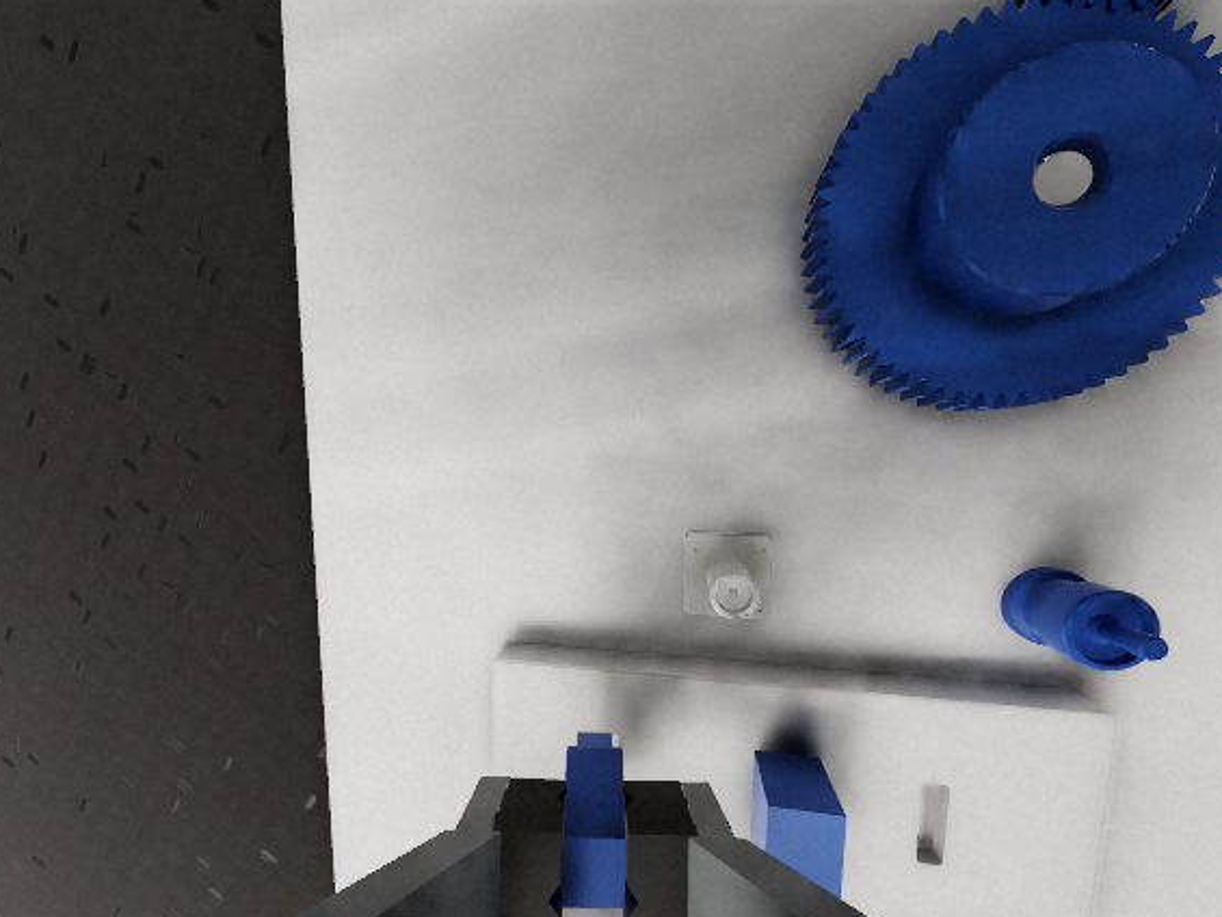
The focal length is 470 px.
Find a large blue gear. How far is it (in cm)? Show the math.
Position in the image: (1002, 312)
Opposite edges: (925, 43), (1139, 364)
Size in the image = √((1139 − 925)² + (364 − 43)²) = 386 px
Physical size ≈ 6.2 cm
Depth = focal length × physical size ÷ size in the image = 470 × 6.2 ÷ 386 = 7.5 cm
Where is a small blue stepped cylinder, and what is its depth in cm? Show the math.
Position in the image: (1123, 643)
Opposite edges: (1072, 659), (1099, 584)
Size in the image = √((1099 − 1072)² + (659 − 584)²) = 80 px
Physical size ≈ 1.3 cm
Depth = focal length × physical size ÷ size in the image = 470 × 1.3 ÷ 80 = 7.6 cm
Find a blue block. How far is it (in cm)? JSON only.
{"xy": [604, 885], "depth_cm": 6.7}
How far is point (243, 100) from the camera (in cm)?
11.4
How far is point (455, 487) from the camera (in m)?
0.110
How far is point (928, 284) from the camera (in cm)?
7.9
